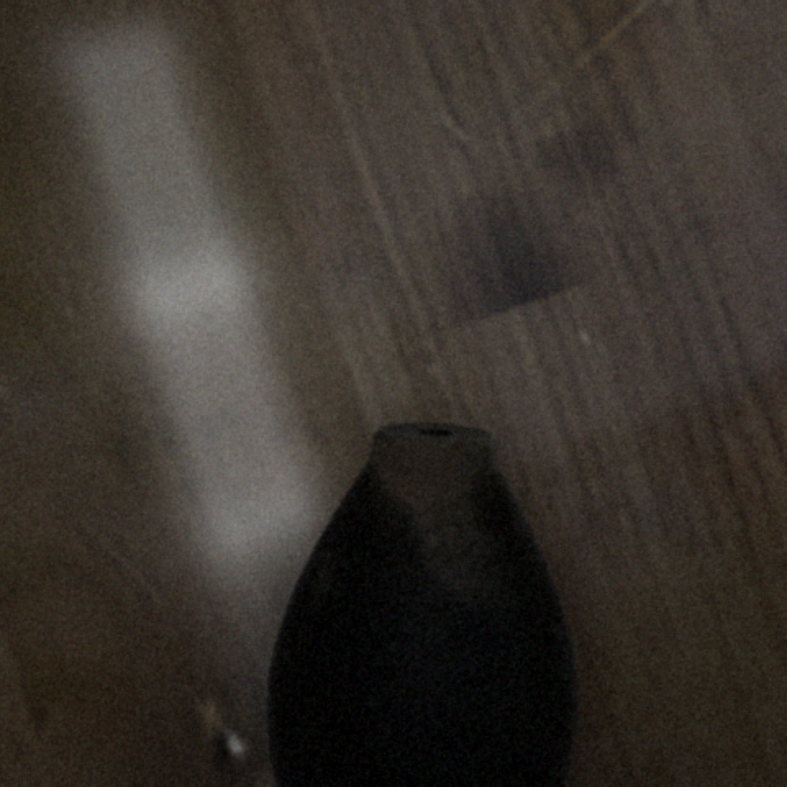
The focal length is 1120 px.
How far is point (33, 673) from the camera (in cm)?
21.2
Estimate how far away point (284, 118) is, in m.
0.229
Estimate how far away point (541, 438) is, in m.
0.229
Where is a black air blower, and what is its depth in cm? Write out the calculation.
Position in the image: (445, 587)
Opposite edges: (287, 605), (562, 605)
Span in pixels = 562 − 287 = 275 px
True span ≈ 4.5 cm
Depth = focal length × true span / span in pixels = 1120 × 4.5 / 275 = 18.3 cm
